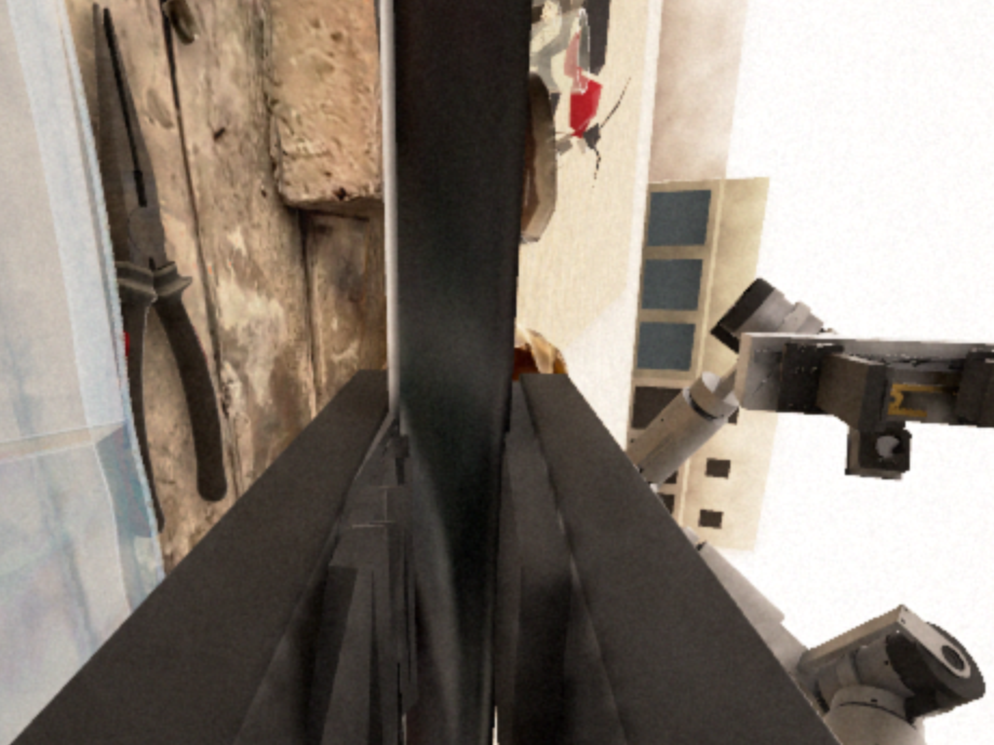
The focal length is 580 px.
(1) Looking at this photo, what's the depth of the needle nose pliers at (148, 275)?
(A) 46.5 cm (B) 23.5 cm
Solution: (B)
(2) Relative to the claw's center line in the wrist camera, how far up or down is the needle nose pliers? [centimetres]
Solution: 1.4 cm up.
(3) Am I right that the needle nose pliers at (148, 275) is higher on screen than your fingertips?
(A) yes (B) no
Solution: (A)
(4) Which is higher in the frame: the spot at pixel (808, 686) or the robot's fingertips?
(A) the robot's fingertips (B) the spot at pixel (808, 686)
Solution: (A)
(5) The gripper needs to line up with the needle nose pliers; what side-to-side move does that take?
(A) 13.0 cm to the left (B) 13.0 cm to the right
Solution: (A)
